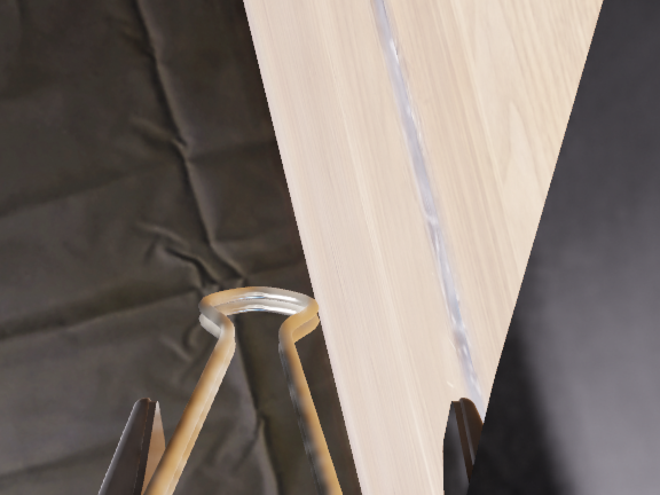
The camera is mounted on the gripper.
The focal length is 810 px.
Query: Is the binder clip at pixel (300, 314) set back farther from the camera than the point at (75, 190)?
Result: no
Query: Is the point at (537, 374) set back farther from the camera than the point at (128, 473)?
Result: no
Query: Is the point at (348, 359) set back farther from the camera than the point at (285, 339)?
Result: yes
